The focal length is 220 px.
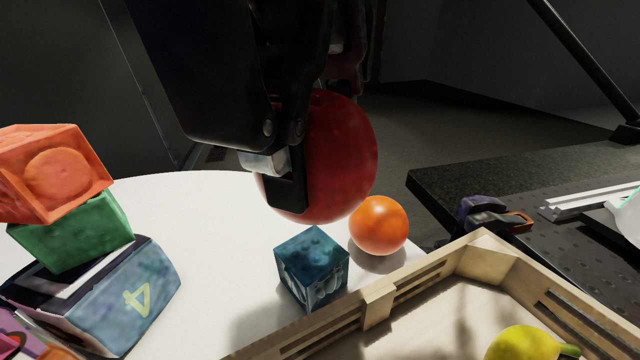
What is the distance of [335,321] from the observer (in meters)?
0.187

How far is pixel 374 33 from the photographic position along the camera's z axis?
146 millimetres

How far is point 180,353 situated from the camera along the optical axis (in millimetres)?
199

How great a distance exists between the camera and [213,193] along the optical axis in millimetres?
400

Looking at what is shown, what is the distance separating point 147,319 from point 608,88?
1006mm

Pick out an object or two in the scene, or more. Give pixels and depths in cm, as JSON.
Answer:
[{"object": "orange fruit", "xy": [385, 230], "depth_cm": 23.7}, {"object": "teal block", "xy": [301, 269], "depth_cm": 20.8}, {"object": "orange block", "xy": [54, 162], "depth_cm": 15.4}]

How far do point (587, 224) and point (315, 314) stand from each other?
415mm

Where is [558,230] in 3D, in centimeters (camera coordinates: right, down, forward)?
(35.9, 7.5, 33.4)

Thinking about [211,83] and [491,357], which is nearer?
[211,83]

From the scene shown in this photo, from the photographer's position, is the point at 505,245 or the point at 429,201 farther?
the point at 429,201

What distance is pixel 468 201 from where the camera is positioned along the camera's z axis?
1.087ft

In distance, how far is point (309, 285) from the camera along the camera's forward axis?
0.192 meters

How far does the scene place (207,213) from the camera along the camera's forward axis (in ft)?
1.170

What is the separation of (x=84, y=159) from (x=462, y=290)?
0.365m

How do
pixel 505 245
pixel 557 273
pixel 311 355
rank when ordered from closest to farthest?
pixel 311 355 < pixel 505 245 < pixel 557 273

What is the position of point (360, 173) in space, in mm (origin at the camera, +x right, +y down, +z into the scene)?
(20, -3, 108)

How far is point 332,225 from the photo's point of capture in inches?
12.79

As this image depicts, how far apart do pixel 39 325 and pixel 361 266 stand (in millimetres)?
297
